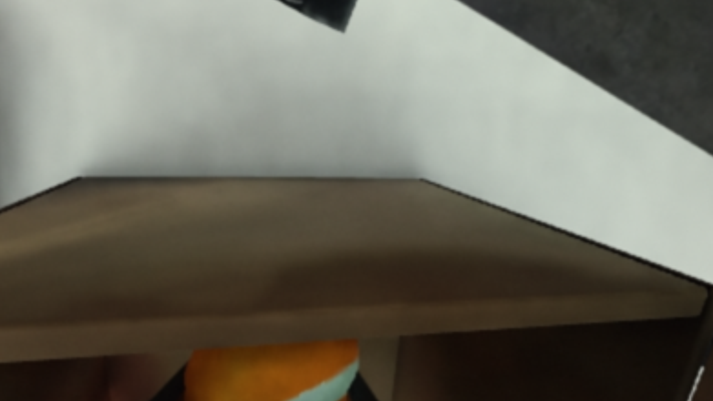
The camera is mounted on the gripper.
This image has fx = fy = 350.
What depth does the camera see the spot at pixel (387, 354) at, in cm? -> About 19.2 cm.
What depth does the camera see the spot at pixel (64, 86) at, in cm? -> About 11.7 cm.
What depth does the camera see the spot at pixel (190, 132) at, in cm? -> About 13.6 cm.
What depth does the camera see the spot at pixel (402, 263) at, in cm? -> About 7.1 cm.
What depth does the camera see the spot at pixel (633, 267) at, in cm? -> About 8.2 cm.
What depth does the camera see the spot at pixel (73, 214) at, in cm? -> About 8.0 cm.
